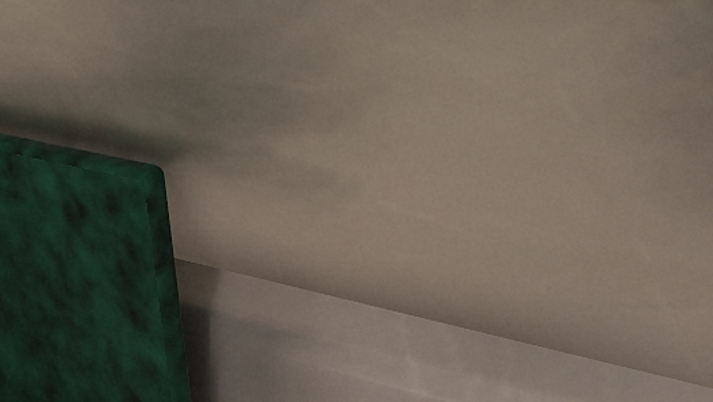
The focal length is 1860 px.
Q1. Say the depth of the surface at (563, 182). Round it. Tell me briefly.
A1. The camera sees the surface at (563, 182) at a depth of 25 centimeters.

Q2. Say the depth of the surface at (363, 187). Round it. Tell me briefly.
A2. The camera sees the surface at (363, 187) at a depth of 28 centimeters.

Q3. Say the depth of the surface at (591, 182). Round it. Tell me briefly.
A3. The camera sees the surface at (591, 182) at a depth of 24 centimeters.

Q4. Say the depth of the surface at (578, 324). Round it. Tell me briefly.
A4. The camera sees the surface at (578, 324) at a depth of 28 centimeters.

